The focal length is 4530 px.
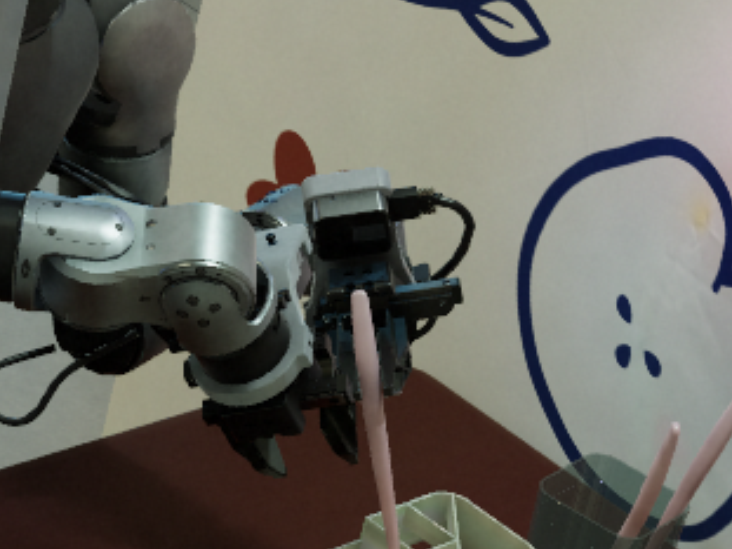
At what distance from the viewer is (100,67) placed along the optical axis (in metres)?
2.60

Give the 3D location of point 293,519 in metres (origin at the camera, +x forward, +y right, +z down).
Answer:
(2.793, -0.045, 0.151)

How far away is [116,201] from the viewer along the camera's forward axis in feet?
7.42

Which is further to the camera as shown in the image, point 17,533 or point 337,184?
point 17,533

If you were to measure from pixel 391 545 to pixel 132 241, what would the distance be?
299 mm

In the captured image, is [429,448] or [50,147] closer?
[50,147]

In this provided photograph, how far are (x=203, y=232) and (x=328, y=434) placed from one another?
164mm

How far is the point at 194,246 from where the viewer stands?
7.343ft

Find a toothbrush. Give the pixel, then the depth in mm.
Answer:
(370, 380), 2446 mm

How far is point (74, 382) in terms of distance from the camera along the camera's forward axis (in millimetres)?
4342

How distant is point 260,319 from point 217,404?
70mm

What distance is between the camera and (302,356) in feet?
7.54

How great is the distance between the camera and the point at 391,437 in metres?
2.91

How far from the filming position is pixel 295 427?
2319mm

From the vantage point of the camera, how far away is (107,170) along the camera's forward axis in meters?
2.65

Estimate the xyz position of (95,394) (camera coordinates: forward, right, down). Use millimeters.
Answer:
(4332, -259, 115)

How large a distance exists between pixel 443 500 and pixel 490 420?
1.031 ft
